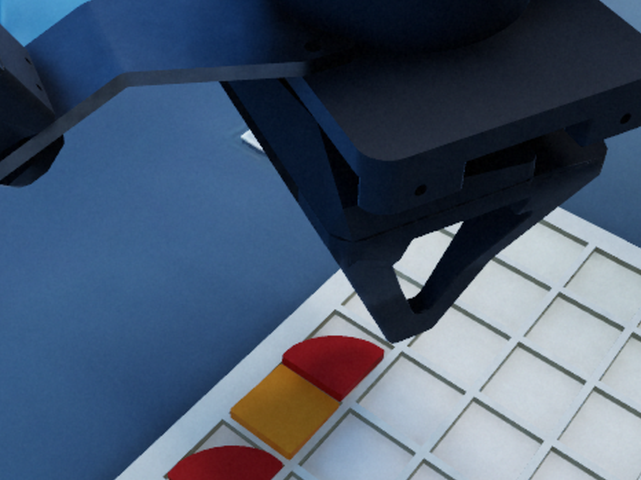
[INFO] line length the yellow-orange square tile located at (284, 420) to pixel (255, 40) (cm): 14.1
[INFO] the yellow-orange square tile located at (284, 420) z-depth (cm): 26.4
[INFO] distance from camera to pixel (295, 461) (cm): 25.8
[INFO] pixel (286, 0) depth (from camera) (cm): 16.5
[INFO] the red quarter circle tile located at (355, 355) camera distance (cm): 28.2
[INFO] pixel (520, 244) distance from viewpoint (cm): 32.5
